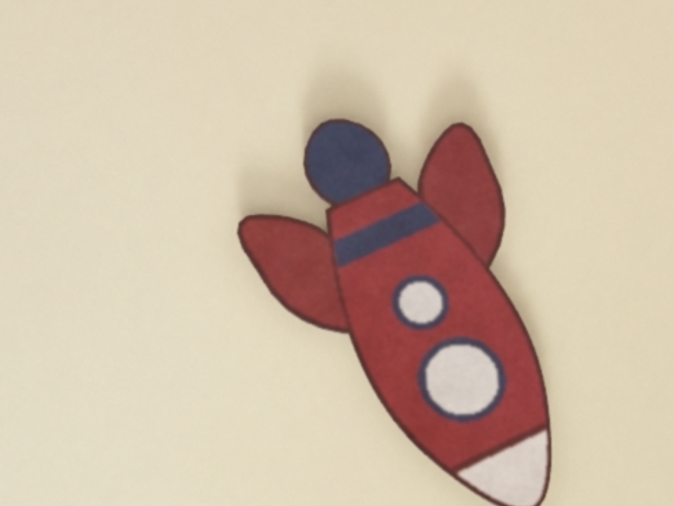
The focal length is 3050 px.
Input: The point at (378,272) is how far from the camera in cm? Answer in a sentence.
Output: The camera is 51.2 cm from the point at (378,272).
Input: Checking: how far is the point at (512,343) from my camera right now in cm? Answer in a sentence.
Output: It's about 51.1 cm away.
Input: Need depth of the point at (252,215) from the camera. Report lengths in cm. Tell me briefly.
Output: Roughly 51.2 cm from the viewpoint.
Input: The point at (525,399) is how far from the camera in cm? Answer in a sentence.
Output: Its depth is about 50.7 cm.
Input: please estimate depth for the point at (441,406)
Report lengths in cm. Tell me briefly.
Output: Roughly 50.6 cm.
